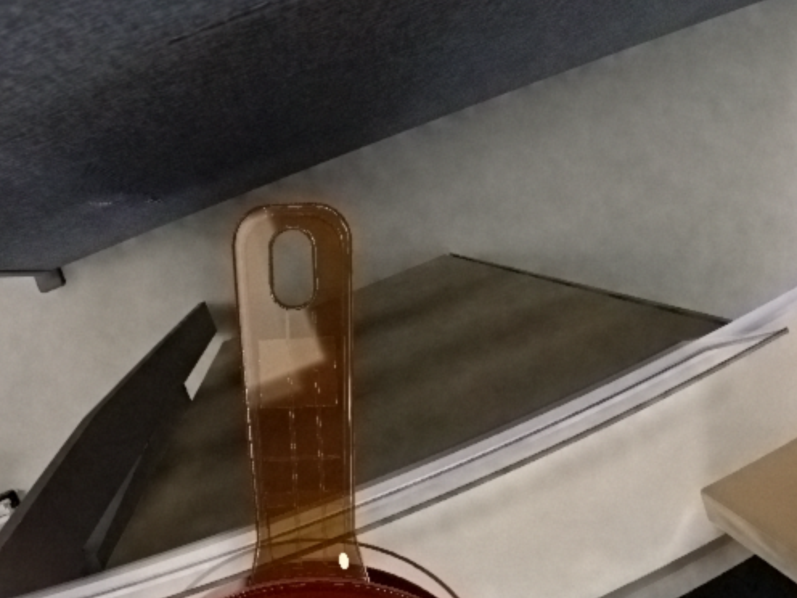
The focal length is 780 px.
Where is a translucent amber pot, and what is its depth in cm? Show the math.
Position in the image: (307, 442)
Opposite edges: (262, 206), (300, 581)
Size in the image = sqrt((300 - 262)^2 + (581 - 206)^2) = 377 px
Actual size: about 7.1 cm
Depth = focal length * actual size / size in the image = 780 * 7.1 / 377 = 14.7 cm
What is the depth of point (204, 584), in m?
0.143
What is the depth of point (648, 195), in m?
0.865
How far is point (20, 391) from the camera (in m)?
0.818
